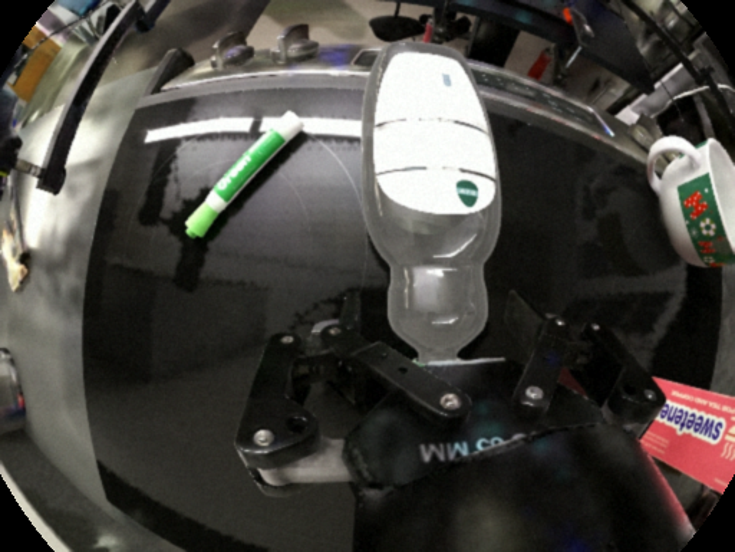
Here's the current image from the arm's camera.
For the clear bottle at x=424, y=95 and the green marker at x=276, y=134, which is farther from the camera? green marker
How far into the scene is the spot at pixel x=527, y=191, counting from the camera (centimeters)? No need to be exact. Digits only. 19
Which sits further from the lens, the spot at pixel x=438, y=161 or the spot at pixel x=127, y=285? spot at pixel x=127, y=285
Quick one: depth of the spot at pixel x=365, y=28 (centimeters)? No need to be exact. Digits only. 123
